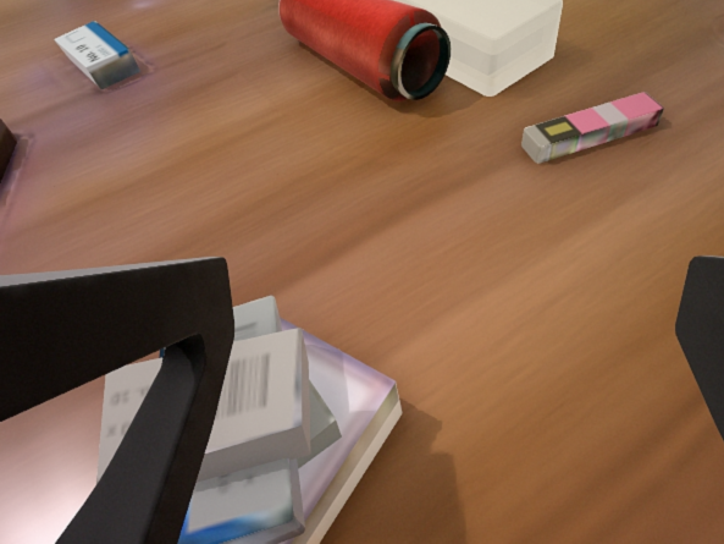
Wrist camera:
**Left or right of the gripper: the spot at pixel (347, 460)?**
left

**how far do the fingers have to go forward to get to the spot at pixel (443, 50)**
258 millimeters

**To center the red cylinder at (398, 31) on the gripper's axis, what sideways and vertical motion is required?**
left 7 millimeters; up 31 millimeters

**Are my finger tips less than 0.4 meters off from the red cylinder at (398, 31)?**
yes

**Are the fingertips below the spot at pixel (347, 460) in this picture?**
no

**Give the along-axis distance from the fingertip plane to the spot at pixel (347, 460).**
53 millimeters

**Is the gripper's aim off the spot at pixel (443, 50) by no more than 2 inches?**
yes

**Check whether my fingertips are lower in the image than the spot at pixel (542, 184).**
yes

